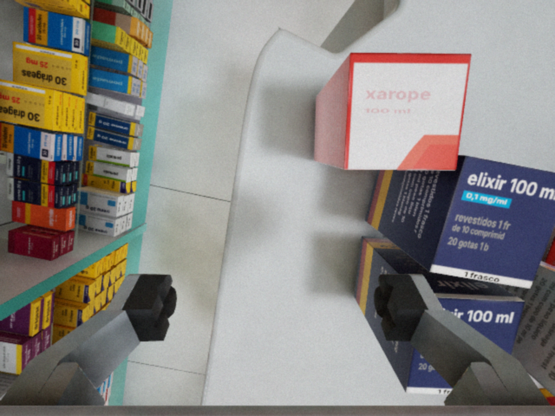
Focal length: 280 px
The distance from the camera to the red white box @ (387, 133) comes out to 5.7 inches.
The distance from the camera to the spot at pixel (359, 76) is 5.5 inches.
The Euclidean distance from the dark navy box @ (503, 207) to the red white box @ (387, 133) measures 3.0 inches.
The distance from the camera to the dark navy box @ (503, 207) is 6.0 inches.
